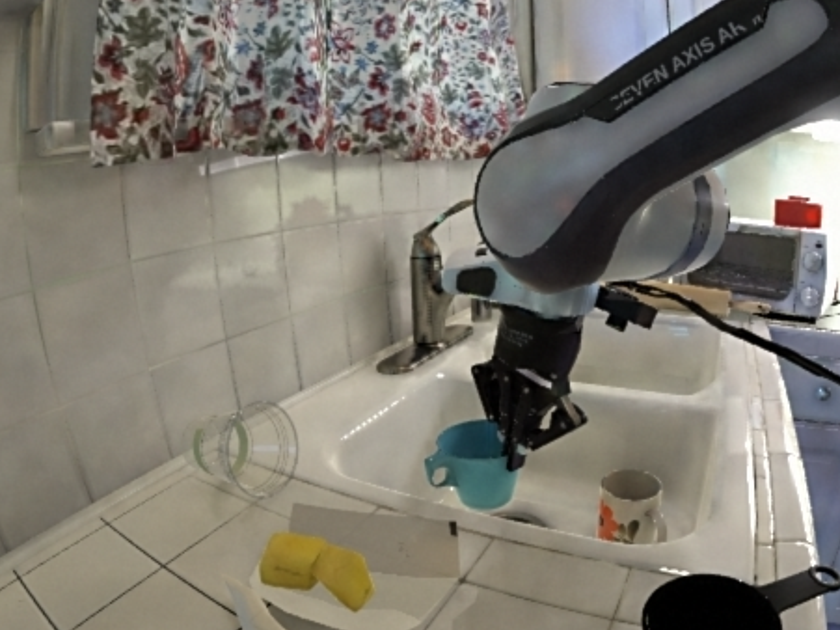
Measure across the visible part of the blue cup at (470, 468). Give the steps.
Actual size ≈ 10.3 cm
Opposite edges: (449, 427), (491, 510)
Size in pixels = √((491 − 449)² + (510 − 427)²) = 93 px
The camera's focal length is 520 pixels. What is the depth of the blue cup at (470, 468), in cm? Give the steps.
Depth = focal length × actual size / size in pixels = 520 × 10.3 / 93 = 57.6 cm
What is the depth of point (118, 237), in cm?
40.9
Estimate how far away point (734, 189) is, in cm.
147.3
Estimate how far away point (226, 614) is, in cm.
31.0
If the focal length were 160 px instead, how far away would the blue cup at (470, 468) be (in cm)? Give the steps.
Depth = focal length × actual size / size in pixels = 160 × 10.3 / 93 = 17.7 cm
